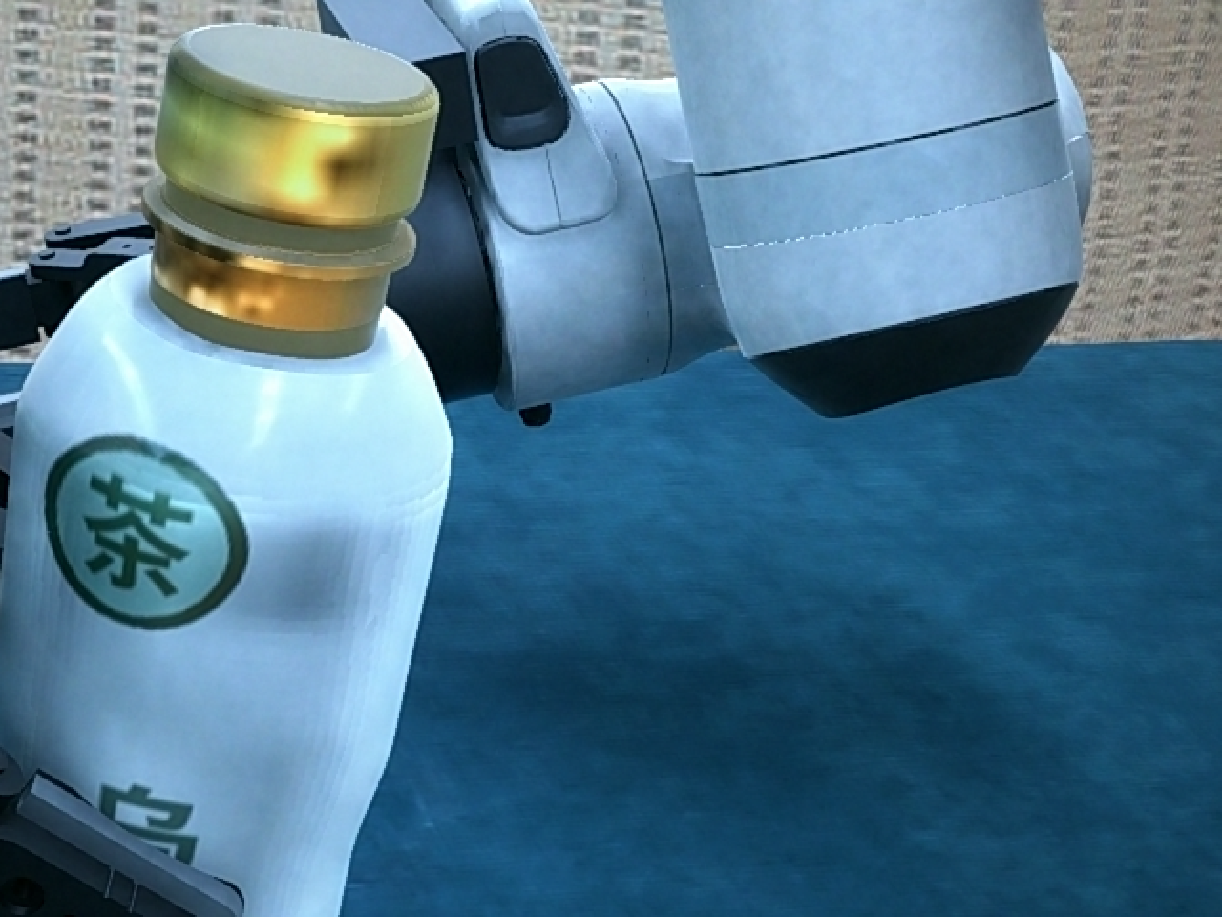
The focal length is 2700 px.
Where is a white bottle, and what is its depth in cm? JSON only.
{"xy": [151, 684], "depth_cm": 37.8}
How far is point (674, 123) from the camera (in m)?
0.757
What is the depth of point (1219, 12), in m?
1.597
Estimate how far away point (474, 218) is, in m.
0.752
